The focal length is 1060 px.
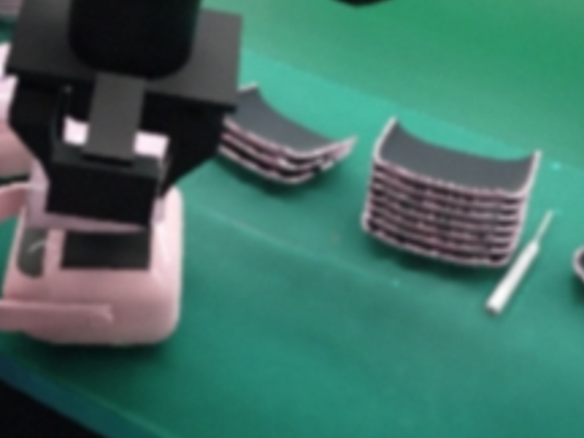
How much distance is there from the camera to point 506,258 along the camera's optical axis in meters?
0.676

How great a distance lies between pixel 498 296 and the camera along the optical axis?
658mm

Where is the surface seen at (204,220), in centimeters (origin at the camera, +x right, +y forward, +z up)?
(-5.9, 71.2, -0.1)

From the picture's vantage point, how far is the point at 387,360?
24.27 inches

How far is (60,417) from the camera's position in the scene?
1.513 m

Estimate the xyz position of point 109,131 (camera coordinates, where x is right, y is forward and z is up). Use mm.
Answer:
(-73, 421, 35)

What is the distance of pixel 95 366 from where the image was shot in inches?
23.40

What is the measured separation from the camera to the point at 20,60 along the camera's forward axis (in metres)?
0.457

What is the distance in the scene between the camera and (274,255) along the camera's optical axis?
2.255 feet

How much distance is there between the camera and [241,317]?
0.637 metres

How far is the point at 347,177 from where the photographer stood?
2.520ft

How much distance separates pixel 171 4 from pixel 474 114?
0.476 metres

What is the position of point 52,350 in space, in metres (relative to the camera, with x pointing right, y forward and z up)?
(-0.135, 0.602, -0.074)
